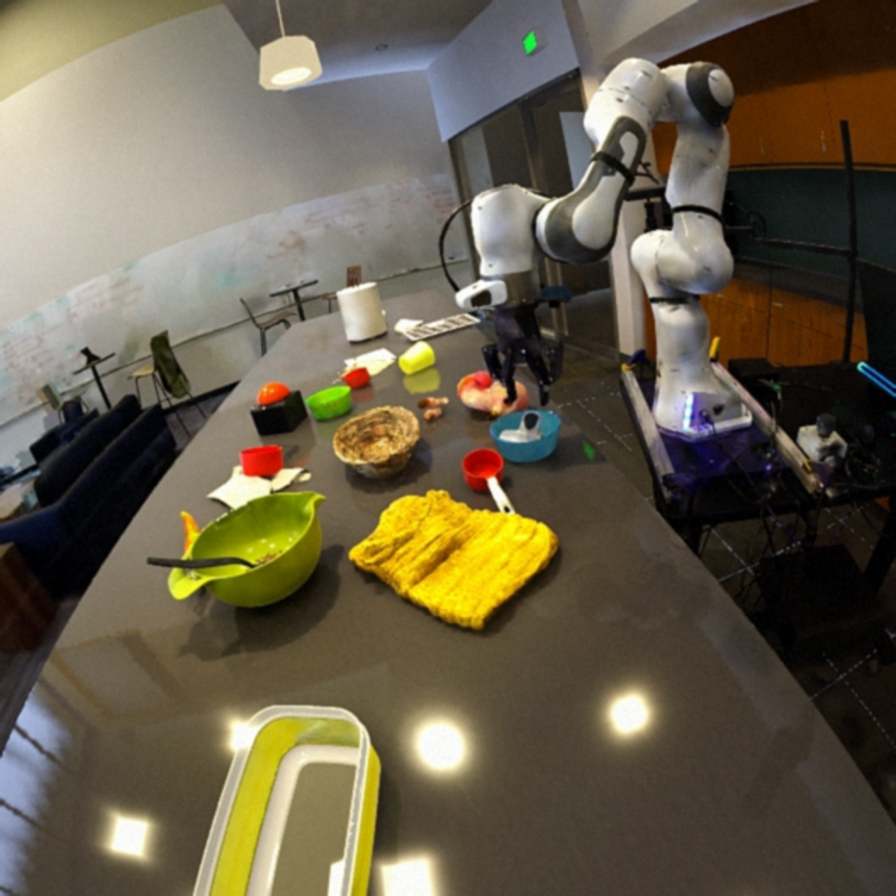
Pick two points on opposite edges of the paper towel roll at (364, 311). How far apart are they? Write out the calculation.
True size ≈ 16.5 cm
Opposite edges: (343, 317), (382, 307)
Size in the image = √((382 − 343)² + (317 − 307)²) = 40 px
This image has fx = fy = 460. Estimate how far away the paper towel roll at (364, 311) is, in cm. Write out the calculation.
Distance from the camera = focal length × true size / size in the image = 460 × 16.5 / 40 = 189.8 cm
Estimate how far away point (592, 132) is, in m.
0.563
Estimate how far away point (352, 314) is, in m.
1.765
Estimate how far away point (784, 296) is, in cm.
175.0
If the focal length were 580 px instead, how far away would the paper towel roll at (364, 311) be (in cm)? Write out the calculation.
Distance from the camera = focal length × true size / size in the image = 580 × 16.5 / 40 = 239.2 cm
